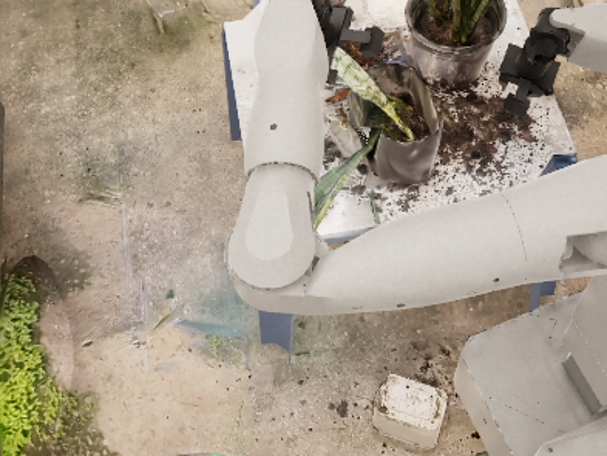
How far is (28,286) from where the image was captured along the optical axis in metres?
2.26

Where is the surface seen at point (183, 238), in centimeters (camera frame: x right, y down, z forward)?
(-32.6, 2.8, 238.0)

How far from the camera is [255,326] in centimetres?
225.6

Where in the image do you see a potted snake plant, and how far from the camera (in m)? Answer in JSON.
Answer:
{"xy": [459, 42], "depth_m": 1.785}

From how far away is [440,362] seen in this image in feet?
7.19

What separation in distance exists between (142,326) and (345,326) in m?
0.52

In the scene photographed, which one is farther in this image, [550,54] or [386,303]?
[550,54]

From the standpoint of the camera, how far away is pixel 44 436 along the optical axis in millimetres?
2123

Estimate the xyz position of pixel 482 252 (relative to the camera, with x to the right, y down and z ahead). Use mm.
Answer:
(206, 28, 1026)

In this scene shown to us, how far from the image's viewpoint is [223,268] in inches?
91.89

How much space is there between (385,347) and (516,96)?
0.84 metres

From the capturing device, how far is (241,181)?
2.45 meters

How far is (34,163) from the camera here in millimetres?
2514

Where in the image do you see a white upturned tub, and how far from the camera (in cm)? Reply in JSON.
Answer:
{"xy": [391, 411], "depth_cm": 203.7}

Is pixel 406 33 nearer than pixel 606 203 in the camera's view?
No

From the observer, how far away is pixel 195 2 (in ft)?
9.08

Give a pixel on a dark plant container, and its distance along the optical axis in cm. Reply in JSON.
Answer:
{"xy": [403, 108], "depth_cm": 178.0}

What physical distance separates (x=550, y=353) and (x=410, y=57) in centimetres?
70.4

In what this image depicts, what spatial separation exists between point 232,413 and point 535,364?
2.363 feet

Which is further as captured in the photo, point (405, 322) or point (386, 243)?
point (405, 322)
